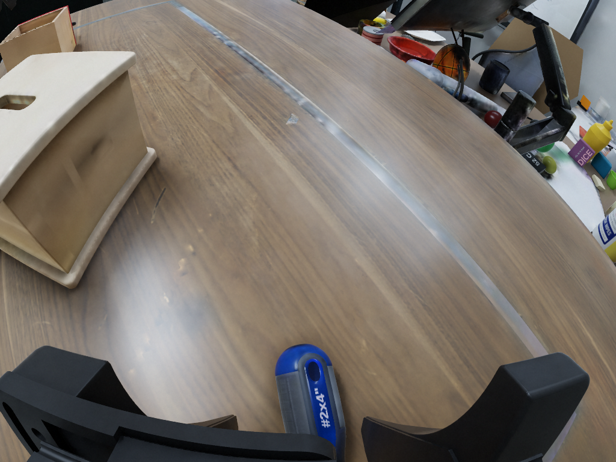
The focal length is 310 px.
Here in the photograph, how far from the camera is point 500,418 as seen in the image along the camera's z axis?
0.04 metres

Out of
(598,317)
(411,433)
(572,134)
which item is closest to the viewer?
(411,433)

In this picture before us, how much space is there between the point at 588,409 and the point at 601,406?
0.099 ft

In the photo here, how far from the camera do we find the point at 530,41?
117.1cm

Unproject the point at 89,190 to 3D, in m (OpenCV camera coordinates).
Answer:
(-0.162, -0.030, 0.190)

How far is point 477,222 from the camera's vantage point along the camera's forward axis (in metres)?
0.28

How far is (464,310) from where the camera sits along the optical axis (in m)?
0.23

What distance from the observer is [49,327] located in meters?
0.17

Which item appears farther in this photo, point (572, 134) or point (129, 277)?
point (572, 134)

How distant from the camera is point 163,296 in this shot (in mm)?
198

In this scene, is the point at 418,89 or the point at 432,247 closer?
the point at 432,247

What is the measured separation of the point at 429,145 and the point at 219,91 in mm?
263

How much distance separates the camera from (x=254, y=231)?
0.785 feet

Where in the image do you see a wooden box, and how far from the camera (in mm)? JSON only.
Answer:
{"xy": [62, 184], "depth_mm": 158}

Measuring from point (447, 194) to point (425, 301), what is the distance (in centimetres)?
13.0

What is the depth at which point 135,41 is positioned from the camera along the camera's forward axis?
1.386ft

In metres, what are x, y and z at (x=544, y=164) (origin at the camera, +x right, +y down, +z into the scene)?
(0.590, -0.166, 0.603)

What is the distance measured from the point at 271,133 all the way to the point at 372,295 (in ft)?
0.63
